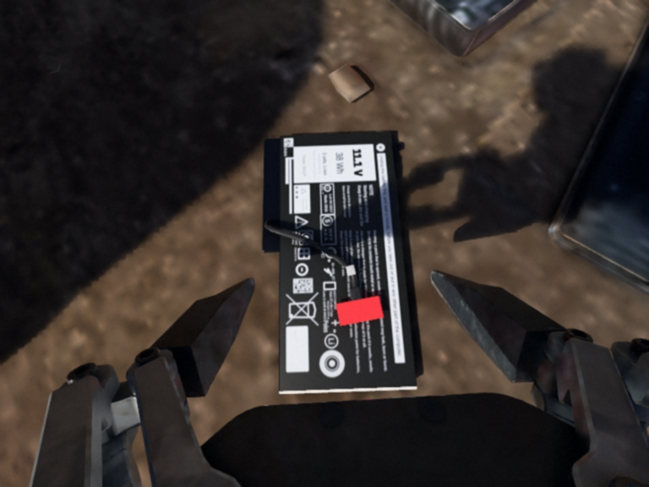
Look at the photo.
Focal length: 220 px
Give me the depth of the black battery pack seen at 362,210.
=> 0.155 metres
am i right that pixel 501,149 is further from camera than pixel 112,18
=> No
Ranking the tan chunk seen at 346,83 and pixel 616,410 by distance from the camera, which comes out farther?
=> The tan chunk seen at 346,83
